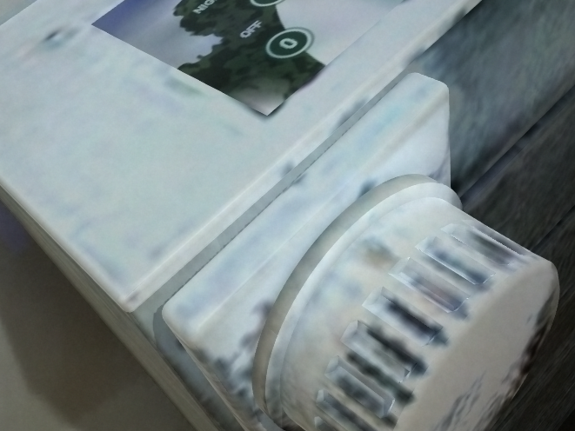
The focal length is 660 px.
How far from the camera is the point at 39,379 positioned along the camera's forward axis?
29.3cm

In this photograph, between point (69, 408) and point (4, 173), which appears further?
point (69, 408)

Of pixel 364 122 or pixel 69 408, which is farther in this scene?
pixel 69 408

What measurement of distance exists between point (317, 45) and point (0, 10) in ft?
0.373

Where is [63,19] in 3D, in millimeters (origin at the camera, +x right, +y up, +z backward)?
(-67, 59, -191)

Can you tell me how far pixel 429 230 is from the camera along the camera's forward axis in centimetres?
13.4

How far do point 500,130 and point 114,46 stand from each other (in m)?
0.113

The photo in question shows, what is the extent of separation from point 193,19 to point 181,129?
4.3cm

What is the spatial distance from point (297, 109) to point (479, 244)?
0.150 ft

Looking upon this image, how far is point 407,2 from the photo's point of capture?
155mm

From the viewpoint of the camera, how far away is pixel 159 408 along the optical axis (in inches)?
14.65

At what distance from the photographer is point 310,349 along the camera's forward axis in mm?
130

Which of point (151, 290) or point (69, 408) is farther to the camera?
point (69, 408)

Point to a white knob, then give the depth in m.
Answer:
[397,368], 0.121 m

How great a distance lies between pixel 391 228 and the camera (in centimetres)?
13.4

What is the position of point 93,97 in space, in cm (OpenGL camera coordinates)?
(-4.8, 3.0, -16.1)

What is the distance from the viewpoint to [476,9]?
15.8 centimetres

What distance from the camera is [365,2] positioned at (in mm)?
159
